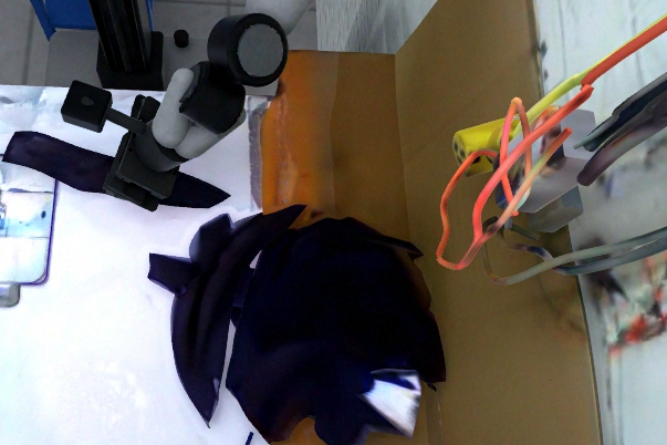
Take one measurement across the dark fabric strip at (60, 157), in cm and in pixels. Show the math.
Actual size: about 5.7 cm
Edges: (54, 179), (66, 141)
Size in pixels = sqrt((66 - 54)^2 + (179 - 141)^2) = 40 px
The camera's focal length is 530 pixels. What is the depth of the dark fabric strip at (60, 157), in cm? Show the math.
Distance = focal length * actual size / size in pixels = 530 * 5.7 / 40 = 75.5 cm
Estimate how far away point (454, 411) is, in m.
0.616
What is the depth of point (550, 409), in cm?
47.5
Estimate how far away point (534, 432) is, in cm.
49.1
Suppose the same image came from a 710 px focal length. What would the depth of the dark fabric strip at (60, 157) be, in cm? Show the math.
Distance = focal length * actual size / size in pixels = 710 * 5.7 / 40 = 101.2 cm
